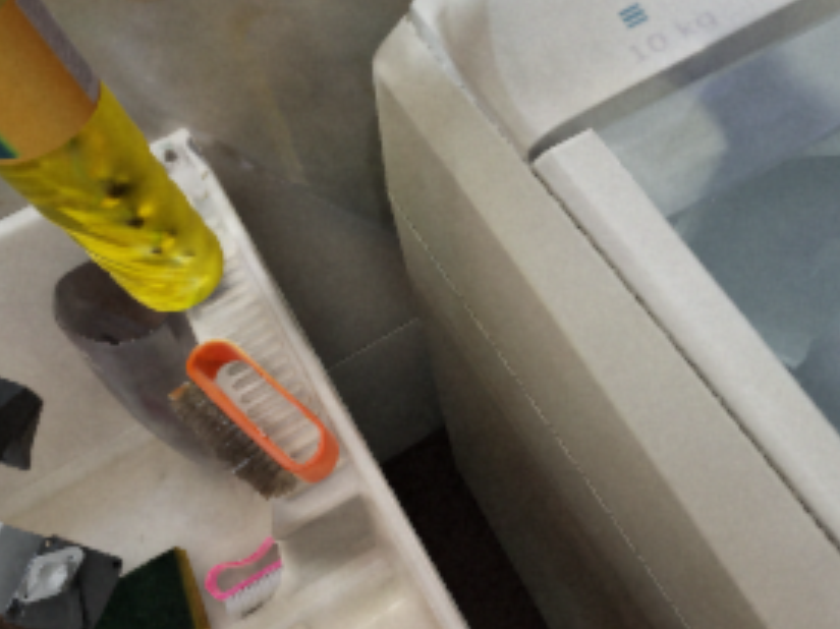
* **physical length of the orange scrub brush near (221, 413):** 95 mm
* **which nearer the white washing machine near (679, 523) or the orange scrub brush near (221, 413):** the white washing machine
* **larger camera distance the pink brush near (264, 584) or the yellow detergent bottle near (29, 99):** the pink brush
